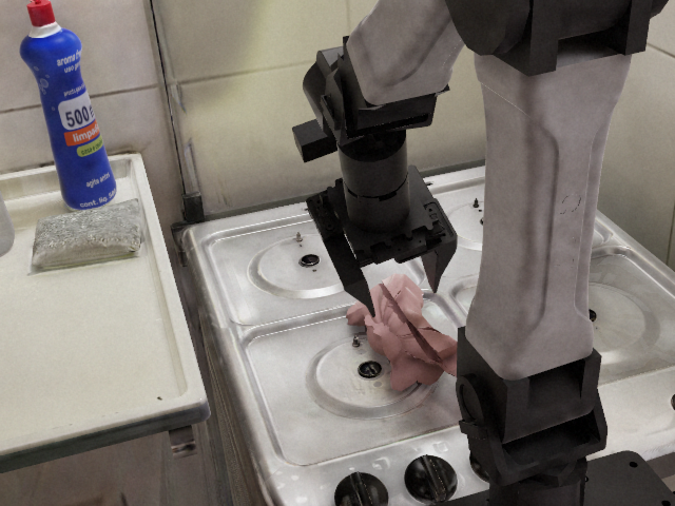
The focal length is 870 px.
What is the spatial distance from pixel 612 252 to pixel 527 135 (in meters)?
0.664

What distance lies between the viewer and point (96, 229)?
961 millimetres

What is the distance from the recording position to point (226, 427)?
118.7 centimetres

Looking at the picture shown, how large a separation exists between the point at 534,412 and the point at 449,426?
0.912 feet

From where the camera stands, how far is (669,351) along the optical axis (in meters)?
0.889

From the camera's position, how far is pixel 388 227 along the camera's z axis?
76.6 cm

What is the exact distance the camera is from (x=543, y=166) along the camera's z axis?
1.451 ft

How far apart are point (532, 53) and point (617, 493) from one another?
356mm

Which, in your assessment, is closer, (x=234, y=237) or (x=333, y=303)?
(x=333, y=303)

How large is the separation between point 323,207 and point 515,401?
345 millimetres

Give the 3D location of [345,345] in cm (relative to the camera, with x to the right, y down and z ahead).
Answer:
(0.8, 9.9, 92.7)

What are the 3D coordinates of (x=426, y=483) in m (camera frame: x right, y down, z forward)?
(0.076, 0.197, 0.742)

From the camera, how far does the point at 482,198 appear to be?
119.6cm

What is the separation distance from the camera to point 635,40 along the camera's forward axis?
418 mm

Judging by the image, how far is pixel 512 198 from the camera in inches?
18.44

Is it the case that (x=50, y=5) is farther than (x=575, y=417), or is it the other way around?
(x=50, y=5)

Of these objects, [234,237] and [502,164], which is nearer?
[502,164]
